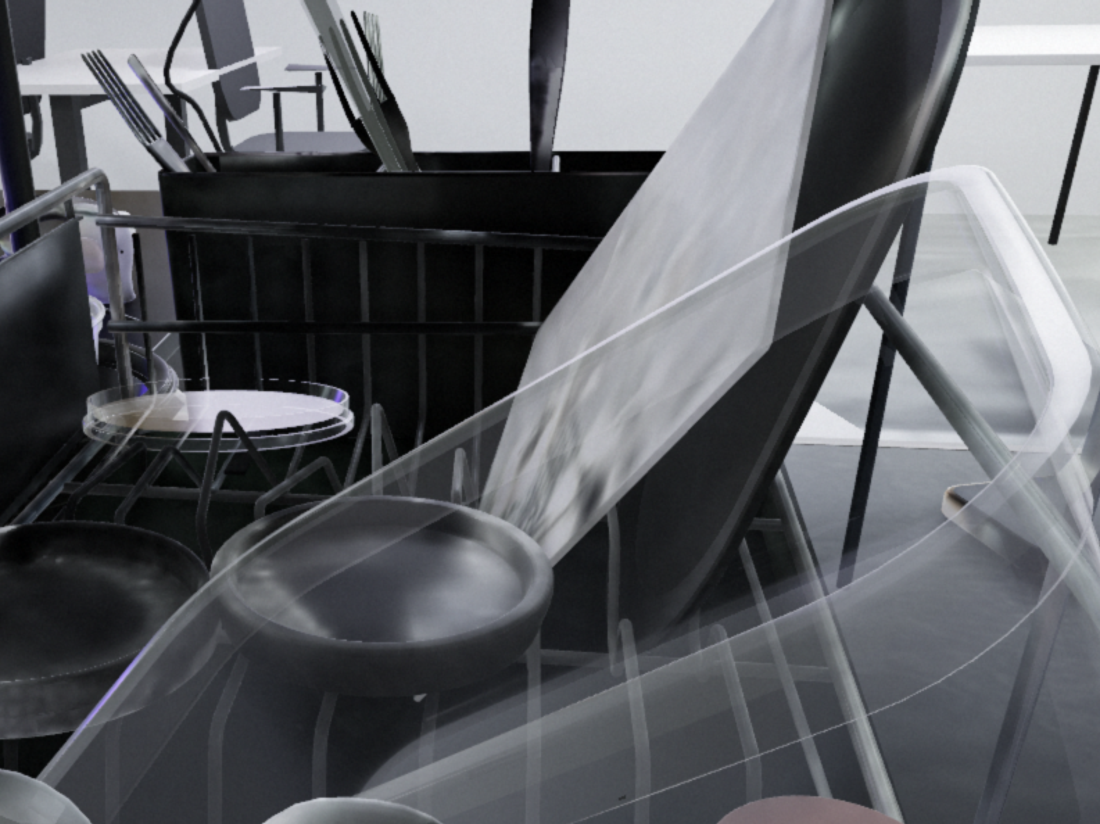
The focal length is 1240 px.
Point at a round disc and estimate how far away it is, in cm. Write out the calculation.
Pixel: (200, 401)
Edges: (86, 415), (353, 415)
Apparent span = 353 - 86 = 267 px
Real span ≈ 9.9 cm
Depth = focal length * real span / apparent span = 1240 * 9.9 / 267 = 46.0 cm
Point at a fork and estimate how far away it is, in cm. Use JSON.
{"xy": [161, 158], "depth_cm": 50.3}
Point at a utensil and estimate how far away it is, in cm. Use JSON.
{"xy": [319, 18], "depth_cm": 48.3}
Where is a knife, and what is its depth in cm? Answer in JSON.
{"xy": [551, 85], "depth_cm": 46.5}
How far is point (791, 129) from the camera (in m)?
0.286
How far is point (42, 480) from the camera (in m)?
0.434
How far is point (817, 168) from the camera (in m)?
0.343
